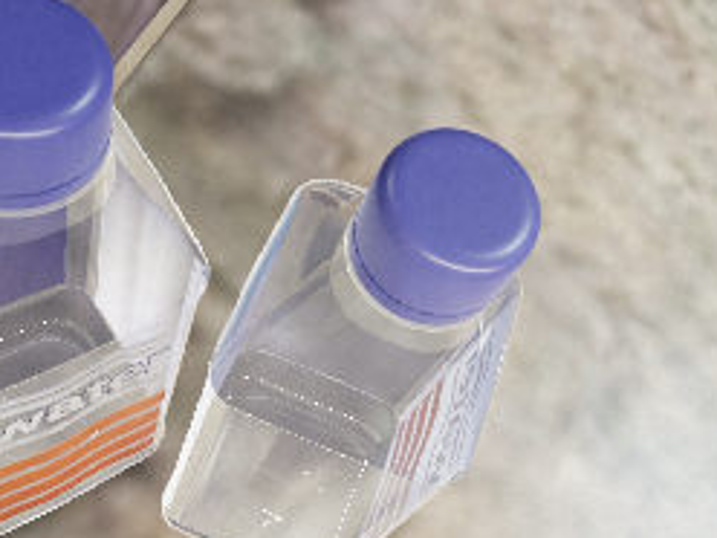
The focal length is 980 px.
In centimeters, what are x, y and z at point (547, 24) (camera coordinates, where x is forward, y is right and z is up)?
(44.7, 8.9, 11.5)

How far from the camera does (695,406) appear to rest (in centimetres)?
37.5

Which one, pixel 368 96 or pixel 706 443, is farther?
pixel 368 96

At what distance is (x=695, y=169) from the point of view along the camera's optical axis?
0.430 m

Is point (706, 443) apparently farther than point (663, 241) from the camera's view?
No

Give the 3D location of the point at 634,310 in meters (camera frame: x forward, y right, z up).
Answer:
(0.388, 0.112, -0.017)

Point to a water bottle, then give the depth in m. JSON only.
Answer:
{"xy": [67, 319], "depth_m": 0.198}

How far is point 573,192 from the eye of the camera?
0.407 m

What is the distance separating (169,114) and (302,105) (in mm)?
50

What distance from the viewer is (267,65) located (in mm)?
397

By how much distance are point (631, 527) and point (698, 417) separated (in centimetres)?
5.5

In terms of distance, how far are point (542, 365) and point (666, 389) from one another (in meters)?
0.053

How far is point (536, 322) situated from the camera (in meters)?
0.375

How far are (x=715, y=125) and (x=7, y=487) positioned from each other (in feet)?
1.106

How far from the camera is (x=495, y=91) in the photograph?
16.58 inches

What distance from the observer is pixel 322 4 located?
1.372 ft

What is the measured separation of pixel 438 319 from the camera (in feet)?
0.592
